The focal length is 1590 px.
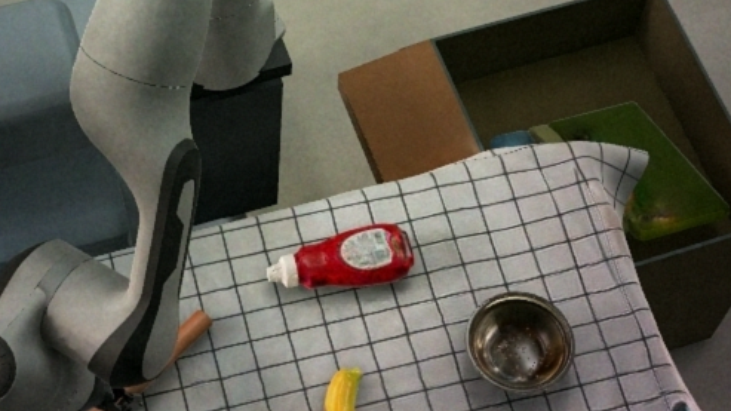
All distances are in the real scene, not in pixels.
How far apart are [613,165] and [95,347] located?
2.851ft

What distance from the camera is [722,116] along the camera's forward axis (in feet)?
8.240

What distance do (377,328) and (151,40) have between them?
25.43 inches

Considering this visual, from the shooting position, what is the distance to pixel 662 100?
2.685 meters

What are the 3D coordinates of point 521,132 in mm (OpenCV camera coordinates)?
(248, -116, 2538)

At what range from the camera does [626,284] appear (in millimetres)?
2010

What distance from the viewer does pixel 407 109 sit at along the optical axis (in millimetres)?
2493

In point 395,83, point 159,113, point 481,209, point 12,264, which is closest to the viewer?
point 159,113

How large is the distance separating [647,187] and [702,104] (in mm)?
193

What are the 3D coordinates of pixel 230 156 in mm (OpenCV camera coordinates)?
(-191, -69, 2249)

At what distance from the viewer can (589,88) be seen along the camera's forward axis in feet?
8.813

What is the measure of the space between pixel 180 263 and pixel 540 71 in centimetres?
129.0

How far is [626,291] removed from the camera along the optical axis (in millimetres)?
2006

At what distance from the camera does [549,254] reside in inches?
79.87

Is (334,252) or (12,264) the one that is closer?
(12,264)

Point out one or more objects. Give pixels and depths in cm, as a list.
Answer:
- red bottle [369, 252]: 195.5 cm
- metal bowl [497, 340]: 195.9 cm

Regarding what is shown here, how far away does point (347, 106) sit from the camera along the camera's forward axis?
2553 millimetres

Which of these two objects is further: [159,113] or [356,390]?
[356,390]
